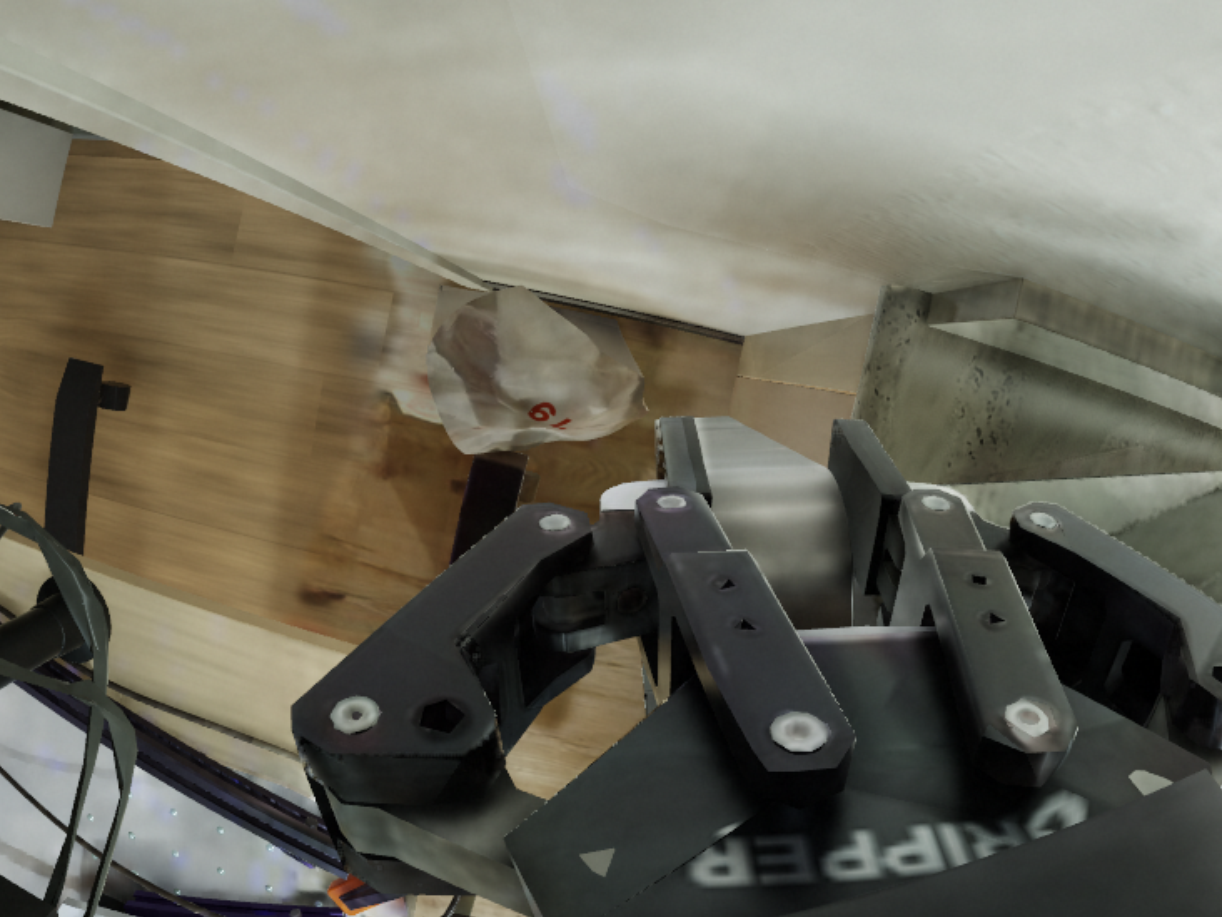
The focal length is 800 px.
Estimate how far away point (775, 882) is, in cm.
6.7
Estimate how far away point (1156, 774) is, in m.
0.079
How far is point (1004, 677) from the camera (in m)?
0.082
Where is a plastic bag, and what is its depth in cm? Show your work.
Location: (476, 369)
Edge pixels: (427, 371), (632, 357)
Size in pixels = √((632 − 427)² + (371 − 357)²) = 205 px
True size ≈ 26.1 cm
Distance from the camera = focal length × true size / size in pixels = 800 × 26.1 / 205 = 101.9 cm
